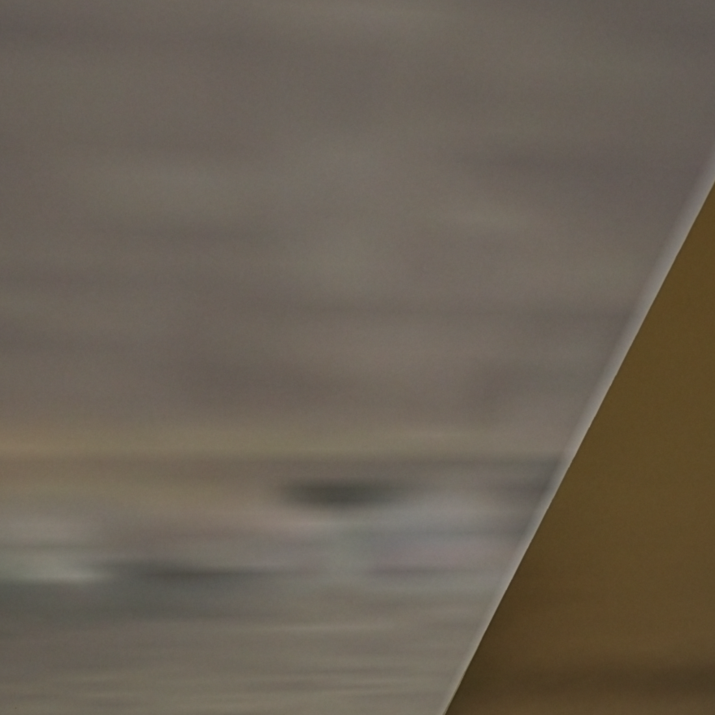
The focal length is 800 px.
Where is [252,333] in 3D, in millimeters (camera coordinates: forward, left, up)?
(257, 34, 8)

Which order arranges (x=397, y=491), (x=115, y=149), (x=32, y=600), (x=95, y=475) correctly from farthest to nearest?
(x=32, y=600)
(x=397, y=491)
(x=95, y=475)
(x=115, y=149)

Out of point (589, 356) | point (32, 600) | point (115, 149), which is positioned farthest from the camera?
point (32, 600)

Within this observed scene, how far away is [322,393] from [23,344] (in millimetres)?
98

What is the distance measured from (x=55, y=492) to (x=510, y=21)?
0.247 metres

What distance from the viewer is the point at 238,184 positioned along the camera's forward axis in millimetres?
212

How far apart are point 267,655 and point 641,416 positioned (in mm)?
266

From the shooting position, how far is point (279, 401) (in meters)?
0.285

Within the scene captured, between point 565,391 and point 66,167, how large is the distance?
7.13 inches

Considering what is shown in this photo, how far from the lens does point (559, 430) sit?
307mm

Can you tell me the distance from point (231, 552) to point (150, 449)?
0.087m

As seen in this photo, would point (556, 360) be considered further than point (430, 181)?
Yes

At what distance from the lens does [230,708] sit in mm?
534

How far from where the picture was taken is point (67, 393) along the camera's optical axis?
275 millimetres

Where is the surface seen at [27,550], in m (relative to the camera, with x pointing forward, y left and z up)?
(0.357, 0.145, -0.085)

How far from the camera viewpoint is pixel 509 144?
0.206 metres

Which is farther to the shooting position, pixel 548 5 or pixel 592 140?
pixel 592 140

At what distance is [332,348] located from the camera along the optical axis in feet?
0.866

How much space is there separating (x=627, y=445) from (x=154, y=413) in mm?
192

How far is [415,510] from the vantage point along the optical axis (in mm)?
348

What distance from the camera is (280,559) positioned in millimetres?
376

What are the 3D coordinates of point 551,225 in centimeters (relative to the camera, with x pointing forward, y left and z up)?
(22.8, -5.6, 3.8)

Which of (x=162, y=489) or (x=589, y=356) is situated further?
(x=162, y=489)
